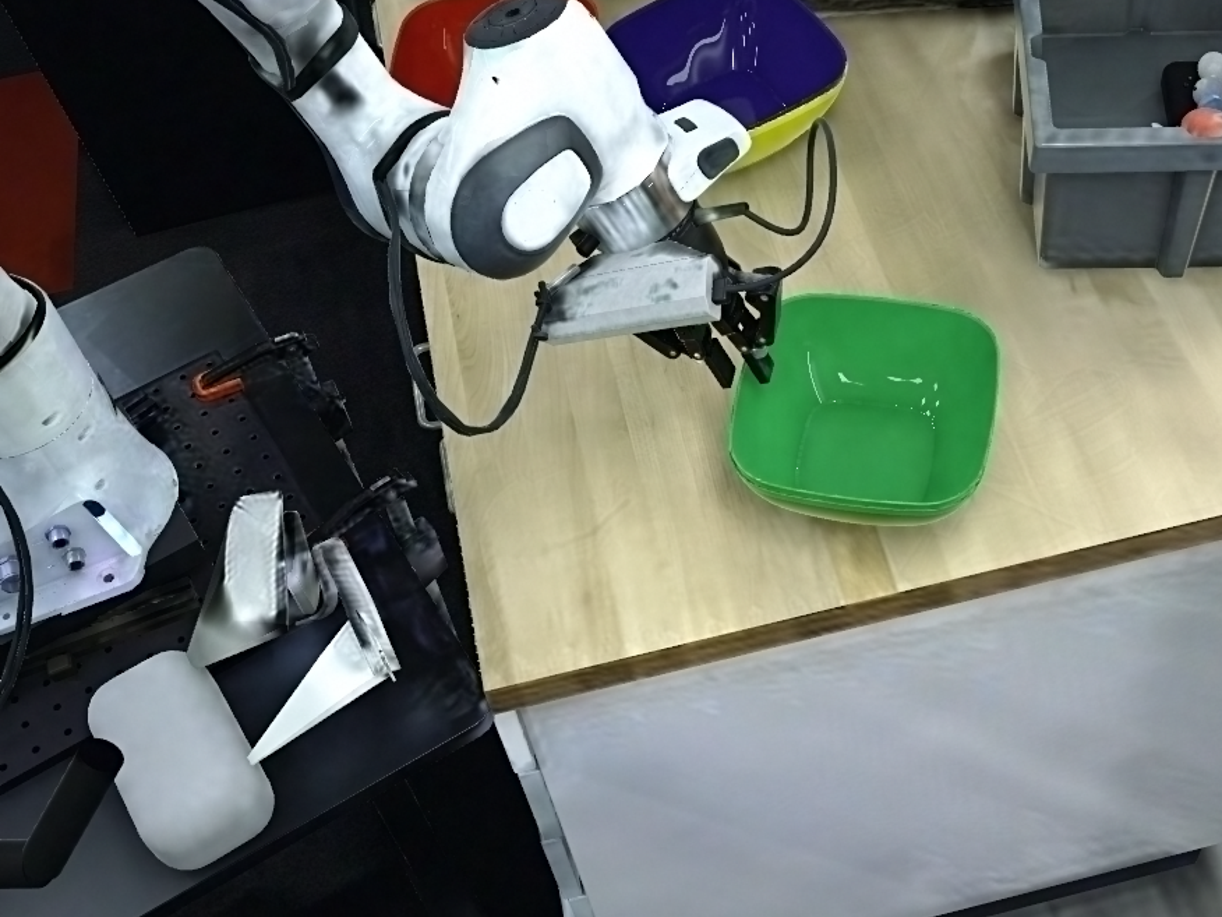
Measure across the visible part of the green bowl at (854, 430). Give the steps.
Real size ≈ 19.8 cm
Edges: (738, 382), (994, 418)
Size in the image = √((994 − 738)² + (418 − 382)²) = 259 px
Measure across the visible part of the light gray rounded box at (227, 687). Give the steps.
Real size ≈ 23.3 cm
Edges: (124, 803), (348, 553)
Size in the image = √((348 − 124)² + (803 − 553)²) = 336 px
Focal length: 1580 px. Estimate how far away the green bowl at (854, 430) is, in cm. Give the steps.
Distance from the camera = focal length × real size / size in the image = 1580 × 19.8 / 259 = 120.8 cm
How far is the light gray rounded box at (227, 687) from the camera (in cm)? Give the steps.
Distance from the camera = focal length × real size / size in the image = 1580 × 23.3 / 336 = 109.6 cm
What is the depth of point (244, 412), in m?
1.37
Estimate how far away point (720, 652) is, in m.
1.21
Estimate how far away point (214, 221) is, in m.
2.79
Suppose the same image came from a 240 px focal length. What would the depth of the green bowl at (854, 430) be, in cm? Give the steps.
Distance from the camera = focal length × real size / size in the image = 240 × 19.8 / 259 = 18.3 cm
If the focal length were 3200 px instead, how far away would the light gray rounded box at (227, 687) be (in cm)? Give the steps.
Distance from the camera = focal length × real size / size in the image = 3200 × 23.3 / 336 = 221.9 cm
